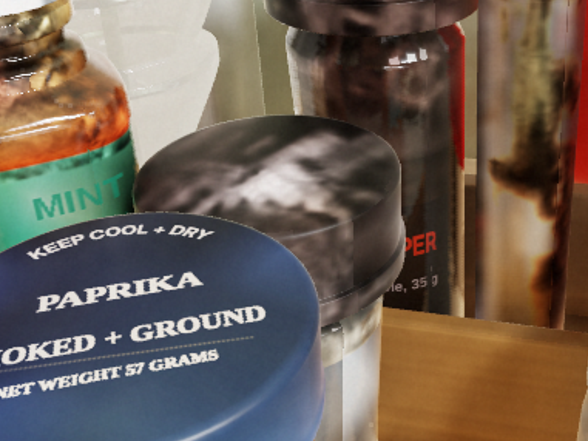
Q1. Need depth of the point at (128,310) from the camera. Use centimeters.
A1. 11.4

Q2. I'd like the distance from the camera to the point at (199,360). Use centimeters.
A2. 10.5

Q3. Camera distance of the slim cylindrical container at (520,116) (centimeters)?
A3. 19.6

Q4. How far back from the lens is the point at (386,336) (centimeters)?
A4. 21.9

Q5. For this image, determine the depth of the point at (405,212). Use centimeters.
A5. 22.4

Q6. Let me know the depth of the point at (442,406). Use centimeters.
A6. 22.4

